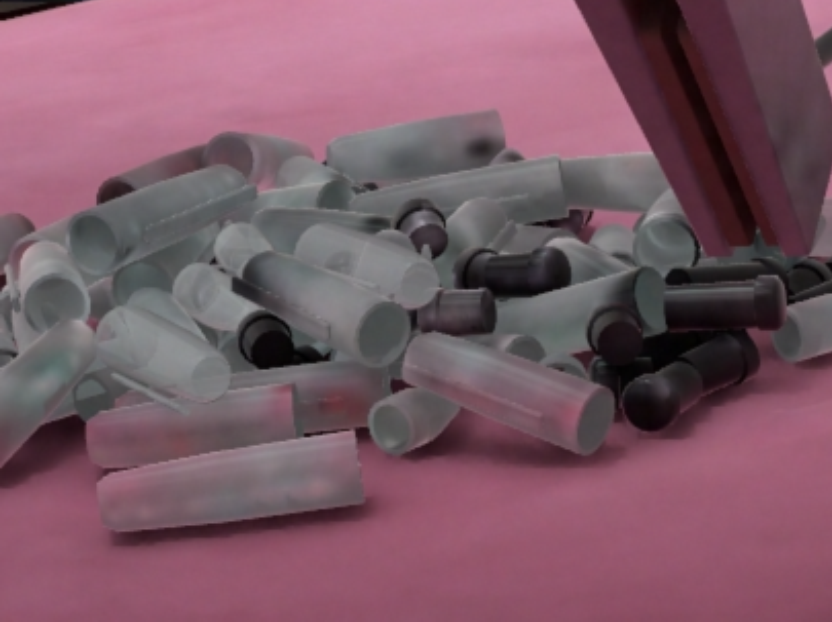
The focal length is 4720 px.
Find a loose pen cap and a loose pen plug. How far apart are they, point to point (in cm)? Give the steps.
Loose pen cap: pixel (512, 380), depth ≈ 70.0 cm
Loose pen plug: pixel (734, 364), depth ≈ 72.2 cm
Difference across the image ≈ 3.3 cm
Depth difference = 72.2 - 70.0 = 2.2 cm
Distance = √(difference across the image² + depth difference²) = √(3.3² + 2.2²) = 4.0 cm
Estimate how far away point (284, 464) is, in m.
0.68
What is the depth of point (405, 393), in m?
0.71
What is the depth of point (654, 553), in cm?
65.3
